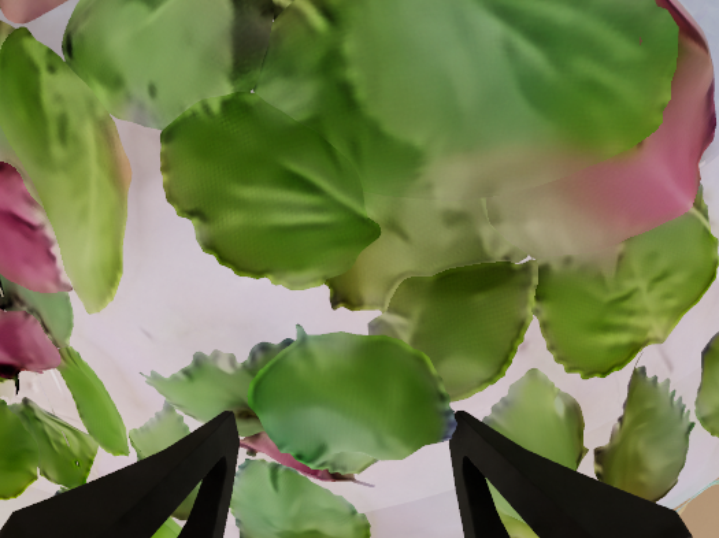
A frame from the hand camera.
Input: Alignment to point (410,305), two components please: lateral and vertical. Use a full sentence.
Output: The alignment correction needed for point (410,305) in the tool frame is 19 millimetres right and 37 millimetres up.
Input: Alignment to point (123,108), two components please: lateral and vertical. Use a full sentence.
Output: The alignment correction needed for point (123,108) in the tool frame is 73 millimetres left and 100 millimetres up.
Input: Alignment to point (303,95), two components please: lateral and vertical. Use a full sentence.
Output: The alignment correction needed for point (303,95) in the tool frame is 11 millimetres left and 96 millimetres up.
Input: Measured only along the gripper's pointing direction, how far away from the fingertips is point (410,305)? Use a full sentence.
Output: The fingertips would come level with point (410,305) after a forward move of 13 millimetres.
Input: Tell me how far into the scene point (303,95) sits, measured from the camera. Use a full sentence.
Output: The depth of point (303,95) is 87 millimetres.
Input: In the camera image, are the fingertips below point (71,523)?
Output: No.
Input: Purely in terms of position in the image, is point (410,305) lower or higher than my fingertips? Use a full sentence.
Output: In the image, point (410,305) appears higher than the fingertips.
